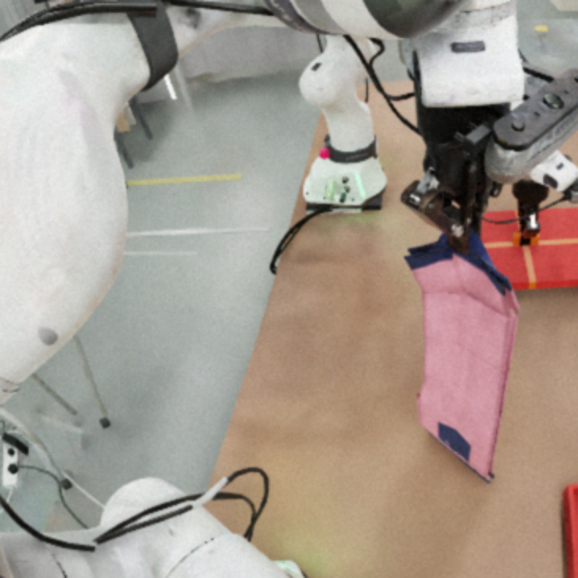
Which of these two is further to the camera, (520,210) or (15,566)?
(520,210)

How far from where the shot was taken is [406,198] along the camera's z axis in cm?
39.3

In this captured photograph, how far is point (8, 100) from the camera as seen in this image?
5.38 inches

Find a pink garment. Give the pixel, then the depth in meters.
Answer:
(452, 382), 0.666 meters

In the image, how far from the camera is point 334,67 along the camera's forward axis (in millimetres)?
1048

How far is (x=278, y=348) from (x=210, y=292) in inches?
49.06

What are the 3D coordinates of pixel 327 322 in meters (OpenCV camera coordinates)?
(0.082, 0.072, 1.105)

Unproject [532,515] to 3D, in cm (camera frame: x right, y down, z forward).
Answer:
(39.0, 37.5, 73.2)

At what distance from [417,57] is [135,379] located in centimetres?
194.9

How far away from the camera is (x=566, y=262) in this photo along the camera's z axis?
96.3 cm

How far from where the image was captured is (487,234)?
1.070 metres

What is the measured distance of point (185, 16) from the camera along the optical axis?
260 mm

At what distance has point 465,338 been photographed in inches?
23.18

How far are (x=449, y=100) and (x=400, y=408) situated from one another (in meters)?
0.740

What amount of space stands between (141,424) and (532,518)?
4.890 feet

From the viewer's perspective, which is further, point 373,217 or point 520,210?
point 373,217

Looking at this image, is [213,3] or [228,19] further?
[228,19]

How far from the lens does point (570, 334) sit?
93.7cm
